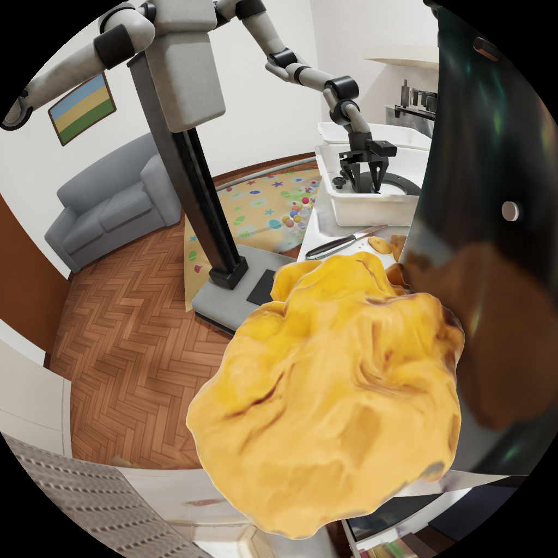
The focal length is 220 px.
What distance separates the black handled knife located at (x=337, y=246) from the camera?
around 372 millimeters
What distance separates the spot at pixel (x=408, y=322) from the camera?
around 150 millimeters
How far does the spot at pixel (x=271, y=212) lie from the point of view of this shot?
around 1726 millimeters
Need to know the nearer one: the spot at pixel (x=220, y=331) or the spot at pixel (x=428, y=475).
the spot at pixel (x=428, y=475)
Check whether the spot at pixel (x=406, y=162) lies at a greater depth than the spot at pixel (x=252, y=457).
yes
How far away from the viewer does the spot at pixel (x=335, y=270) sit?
around 214 millimeters
